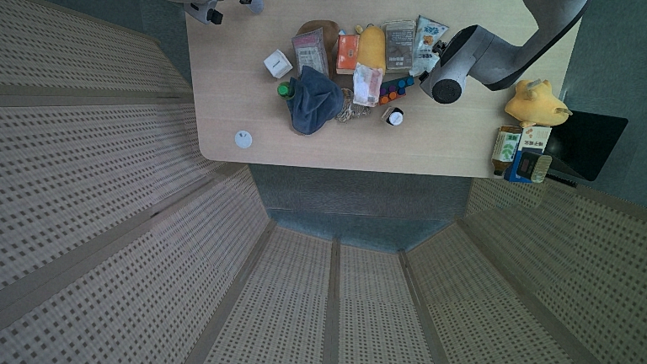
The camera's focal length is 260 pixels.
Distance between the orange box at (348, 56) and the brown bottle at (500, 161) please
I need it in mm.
The segment joining the orange box at (348, 56) and the brown bottle at (500, 161) has a length of 686mm.

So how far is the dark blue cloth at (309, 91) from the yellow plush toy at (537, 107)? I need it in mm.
Measured point to point, the dark blue cloth at (309, 91) and the yellow plush toy at (537, 107) are 775mm apart.

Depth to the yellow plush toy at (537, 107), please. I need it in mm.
The distance between the lens and the yellow plush toy at (537, 107) is 890mm.

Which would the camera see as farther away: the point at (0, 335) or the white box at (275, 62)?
In terms of distance to the camera, between the point at (0, 335) and the white box at (275, 62) the larger belongs to the white box at (275, 62).

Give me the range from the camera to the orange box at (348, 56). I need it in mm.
The distance from the camera to the orange box at (348, 56) is 814mm.

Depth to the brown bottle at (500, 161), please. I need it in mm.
As far as I can tell, the brown bottle at (500, 161) is 983mm from the camera.

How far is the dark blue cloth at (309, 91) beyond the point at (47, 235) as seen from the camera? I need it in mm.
Compared with the point at (47, 235), the dark blue cloth at (309, 91) is farther from the lens by 254mm.

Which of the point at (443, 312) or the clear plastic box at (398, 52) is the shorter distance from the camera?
Between the clear plastic box at (398, 52) and the point at (443, 312), the nearer to the camera turns out to be the clear plastic box at (398, 52).

